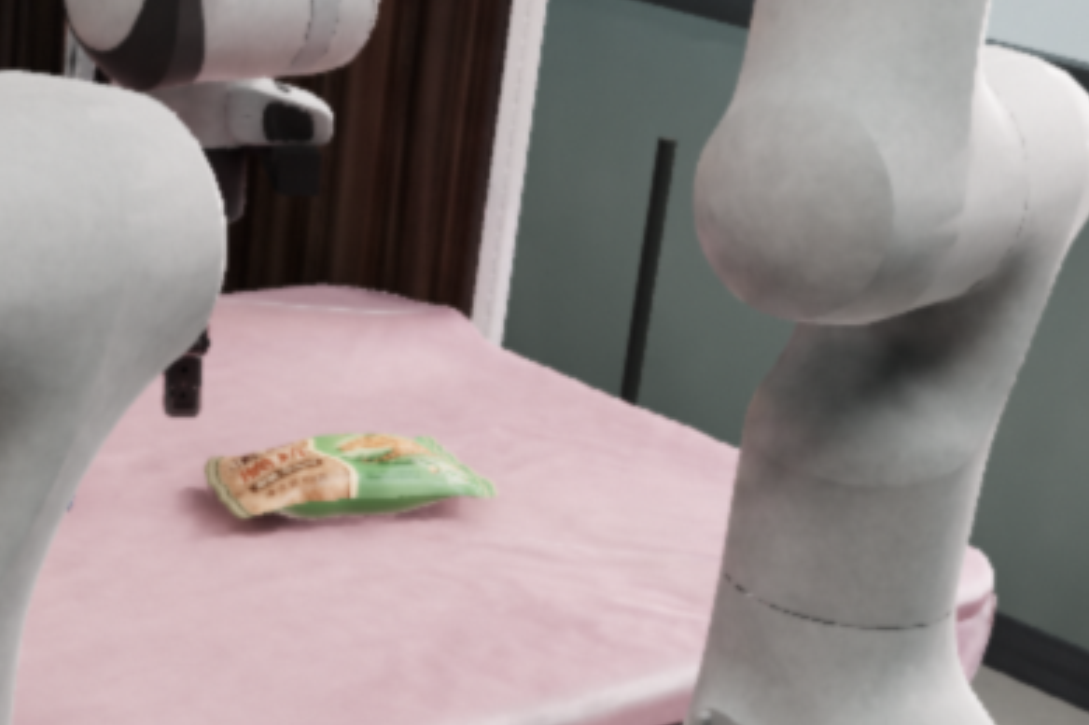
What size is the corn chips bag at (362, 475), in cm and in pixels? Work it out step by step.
Real size ≈ 18.7 cm
Endpoints: (205, 475), (478, 475)
Size in the image = 478 − 205 = 273 px
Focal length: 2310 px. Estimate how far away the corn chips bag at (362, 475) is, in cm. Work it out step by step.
Distance = focal length × real size ÷ size in the image = 2310 × 18.7 ÷ 273 = 158.2 cm
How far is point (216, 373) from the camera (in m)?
1.75
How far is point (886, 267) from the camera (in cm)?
92.2
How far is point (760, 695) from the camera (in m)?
1.05
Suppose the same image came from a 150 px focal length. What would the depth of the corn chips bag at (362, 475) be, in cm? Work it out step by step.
Distance = focal length × real size ÷ size in the image = 150 × 18.7 ÷ 273 = 10.3 cm
